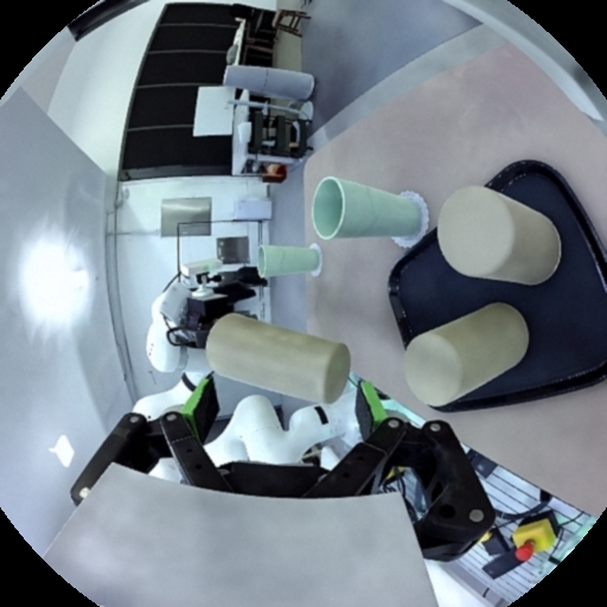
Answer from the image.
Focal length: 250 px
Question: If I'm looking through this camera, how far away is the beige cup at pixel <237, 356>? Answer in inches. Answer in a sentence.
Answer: From where the picture was taken, the beige cup at pixel <237, 356> is about 10.6 inches away.

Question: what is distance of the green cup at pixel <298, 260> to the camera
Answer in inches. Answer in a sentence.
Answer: The green cup at pixel <298, 260> sits 26.3 inches from the camera.

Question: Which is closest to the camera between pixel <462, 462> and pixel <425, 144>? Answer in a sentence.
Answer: Depth-wise, of pixel <462, 462> and pixel <425, 144>, the nearer is pixel <462, 462>.

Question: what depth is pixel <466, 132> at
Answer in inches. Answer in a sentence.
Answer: The camera sees pixel <466, 132> at a depth of 9.7 inches.

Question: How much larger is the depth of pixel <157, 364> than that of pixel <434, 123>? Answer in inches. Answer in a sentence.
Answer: With pixel <434, 123> set to zero depth, pixel <157, 364> sits at 6.5 inches.

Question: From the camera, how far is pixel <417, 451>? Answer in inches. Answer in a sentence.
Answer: The depth of pixel <417, 451> is 3.5 inches.

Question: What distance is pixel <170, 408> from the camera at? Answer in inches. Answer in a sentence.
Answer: From the lens, pixel <170, 408> is about 4.3 inches away.

